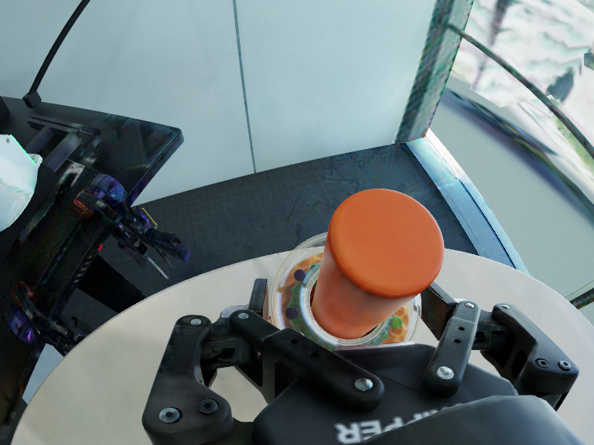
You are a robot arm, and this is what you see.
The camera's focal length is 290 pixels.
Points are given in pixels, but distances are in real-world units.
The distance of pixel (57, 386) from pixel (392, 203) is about 14 inches.
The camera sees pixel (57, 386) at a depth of 8 inches.
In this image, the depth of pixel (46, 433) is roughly 7 inches.
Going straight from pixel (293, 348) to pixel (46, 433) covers 13 inches.
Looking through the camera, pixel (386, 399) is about 3 inches away.
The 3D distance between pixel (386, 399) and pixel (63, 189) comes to 21 inches.
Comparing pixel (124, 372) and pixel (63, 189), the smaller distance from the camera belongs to pixel (124, 372).
